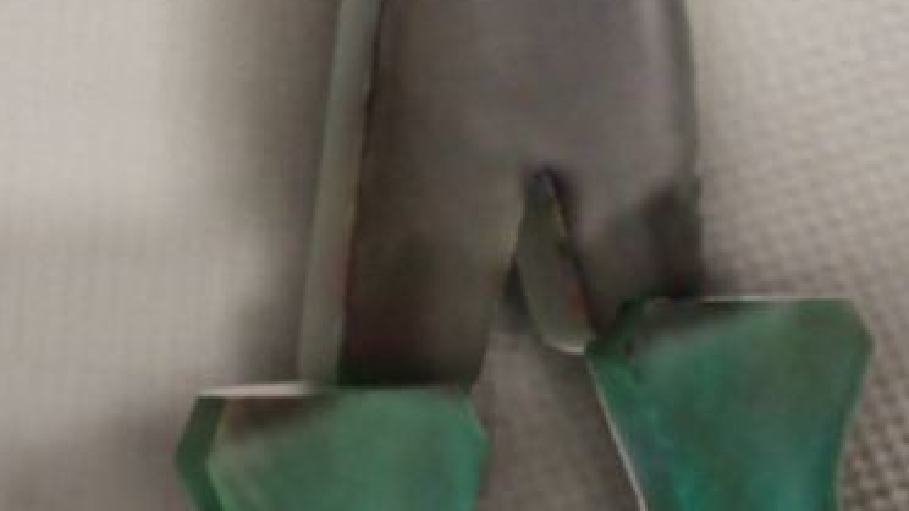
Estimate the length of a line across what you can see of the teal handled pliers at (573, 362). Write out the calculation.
Actual size ≈ 4.2 cm
Opposite edges: (193, 409), (867, 327)
Apparent size = √((867 - 193)² + (409 - 327)²) = 679 px
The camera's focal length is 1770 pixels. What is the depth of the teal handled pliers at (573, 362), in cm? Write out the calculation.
Depth = focal length · actual size / apparent size = 1770 · 4.2 / 679 = 10.9 cm
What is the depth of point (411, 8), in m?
0.105
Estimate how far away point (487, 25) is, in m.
0.107
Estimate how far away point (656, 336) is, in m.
0.107
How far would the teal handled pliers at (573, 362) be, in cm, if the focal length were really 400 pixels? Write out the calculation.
Depth = focal length · actual size / apparent size = 400 · 4.2 / 679 = 2.5 cm
